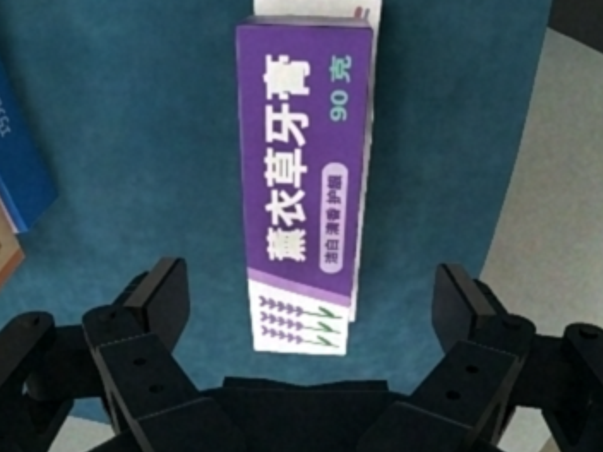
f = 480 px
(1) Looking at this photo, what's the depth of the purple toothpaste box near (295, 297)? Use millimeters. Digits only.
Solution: 253
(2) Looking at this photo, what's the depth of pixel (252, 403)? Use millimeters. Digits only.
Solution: 79
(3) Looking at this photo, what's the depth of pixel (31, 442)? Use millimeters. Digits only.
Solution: 84
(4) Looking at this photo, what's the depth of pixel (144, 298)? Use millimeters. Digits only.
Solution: 117
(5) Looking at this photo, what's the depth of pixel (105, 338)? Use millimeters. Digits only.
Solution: 96
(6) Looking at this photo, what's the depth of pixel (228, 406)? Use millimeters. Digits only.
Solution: 78
